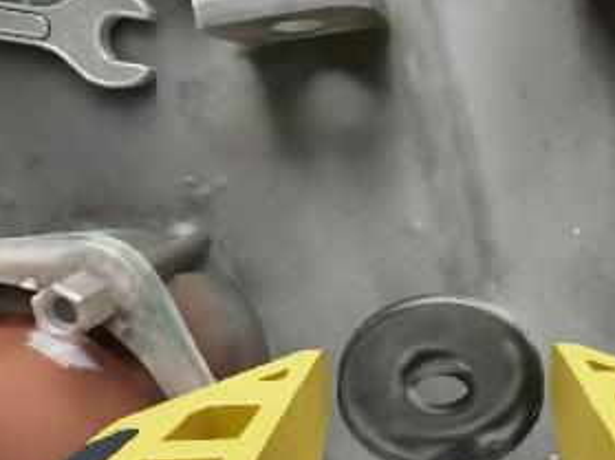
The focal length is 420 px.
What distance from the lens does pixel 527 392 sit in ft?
0.27

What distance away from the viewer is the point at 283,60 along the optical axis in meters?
0.15

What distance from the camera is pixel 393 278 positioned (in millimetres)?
161

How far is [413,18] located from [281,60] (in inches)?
1.95

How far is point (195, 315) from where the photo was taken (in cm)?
16.2

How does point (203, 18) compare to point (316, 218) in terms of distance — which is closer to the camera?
point (203, 18)

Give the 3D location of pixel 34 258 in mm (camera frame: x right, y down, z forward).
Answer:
(-67, 4, 145)

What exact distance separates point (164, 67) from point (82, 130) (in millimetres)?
42

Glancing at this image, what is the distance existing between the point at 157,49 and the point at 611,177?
0.556ft

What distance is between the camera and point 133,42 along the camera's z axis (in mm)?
169

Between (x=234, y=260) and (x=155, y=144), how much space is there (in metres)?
0.05

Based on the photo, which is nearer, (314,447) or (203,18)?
(314,447)

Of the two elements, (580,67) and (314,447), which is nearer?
(314,447)

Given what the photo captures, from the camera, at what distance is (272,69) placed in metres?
0.15

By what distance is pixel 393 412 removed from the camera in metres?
0.09

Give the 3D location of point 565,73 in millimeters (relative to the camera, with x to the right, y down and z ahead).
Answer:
(86, -53, 115)

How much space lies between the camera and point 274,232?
173mm
